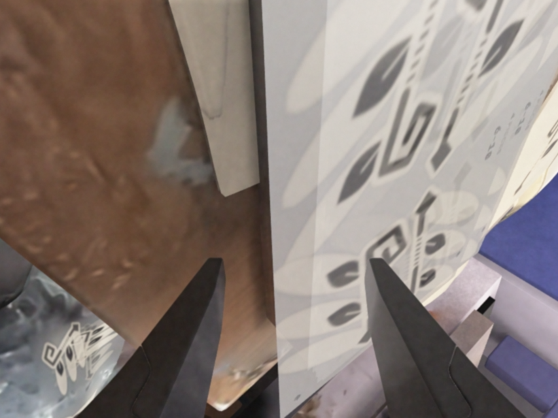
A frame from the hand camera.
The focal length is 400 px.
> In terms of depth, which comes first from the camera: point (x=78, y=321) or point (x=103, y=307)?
Point (x=103, y=307).
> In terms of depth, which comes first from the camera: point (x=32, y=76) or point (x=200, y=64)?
Point (x=32, y=76).
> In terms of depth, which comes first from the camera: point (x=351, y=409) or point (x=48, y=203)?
Point (x=48, y=203).
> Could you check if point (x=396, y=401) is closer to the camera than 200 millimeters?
Yes.
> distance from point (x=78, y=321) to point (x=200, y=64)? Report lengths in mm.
517 millimeters.
